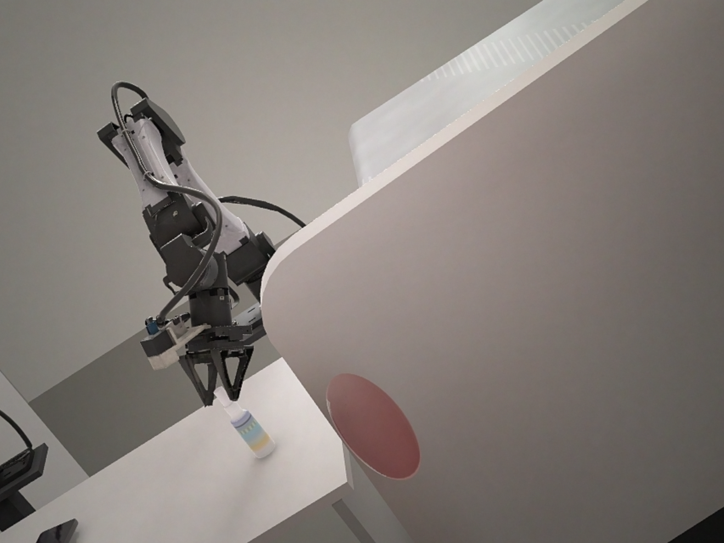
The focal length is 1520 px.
**How far apart, point to point, are the small bottle at (255, 435) and the spot at (204, 233) (m)? Return JSON.**
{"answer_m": 0.29}

**Check: the spot at (210, 215) nearer than 5.2 m to camera? Return JSON.**
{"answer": true}

**Please tell me the depth of the small bottle at (255, 435) as seen from the camera. Use m. Return JSON.**
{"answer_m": 2.13}

